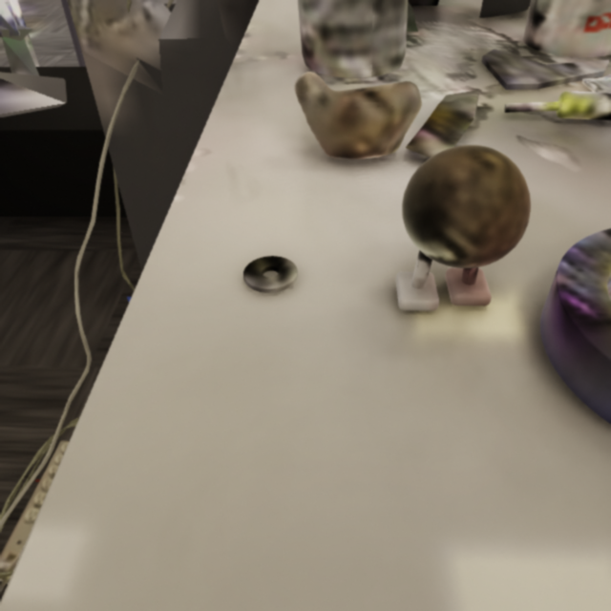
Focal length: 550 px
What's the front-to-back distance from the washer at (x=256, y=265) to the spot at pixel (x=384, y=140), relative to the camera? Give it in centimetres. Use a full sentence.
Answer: Behind the washer at (x=256, y=265), at a greater camera distance, sits the spot at pixel (x=384, y=140), by 6.9 cm.
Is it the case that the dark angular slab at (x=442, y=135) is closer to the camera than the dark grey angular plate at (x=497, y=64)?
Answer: yes
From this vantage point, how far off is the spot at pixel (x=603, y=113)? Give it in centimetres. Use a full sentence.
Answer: The estimated depth of the spot at pixel (x=603, y=113) from the camera is 37.8 cm.
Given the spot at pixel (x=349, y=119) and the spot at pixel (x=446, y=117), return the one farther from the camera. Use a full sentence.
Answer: Of the spot at pixel (x=349, y=119) and the spot at pixel (x=446, y=117), the more remote from the camera is the spot at pixel (x=446, y=117).
